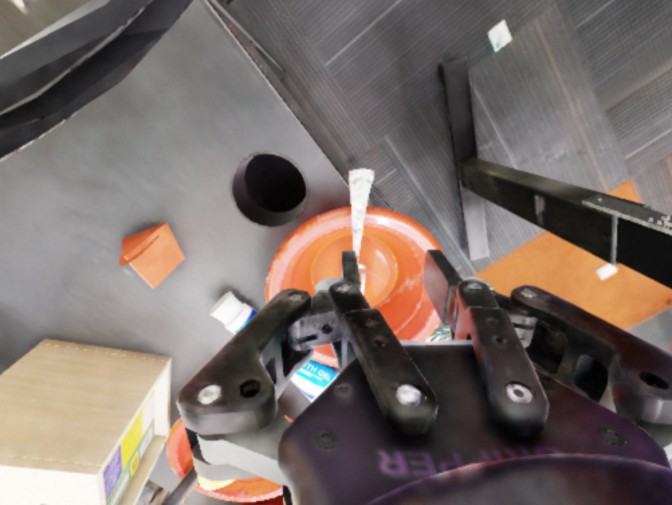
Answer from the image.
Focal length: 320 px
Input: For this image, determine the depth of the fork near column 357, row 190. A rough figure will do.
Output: Maybe 24 centimetres.
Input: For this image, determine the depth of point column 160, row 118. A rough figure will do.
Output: Maybe 28 centimetres.
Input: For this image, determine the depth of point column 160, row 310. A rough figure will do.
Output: Maybe 36 centimetres.
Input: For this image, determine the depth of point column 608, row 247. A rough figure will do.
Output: Maybe 47 centimetres.
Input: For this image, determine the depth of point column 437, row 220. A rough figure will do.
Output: Maybe 111 centimetres.
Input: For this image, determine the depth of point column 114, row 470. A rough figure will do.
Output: Maybe 33 centimetres.
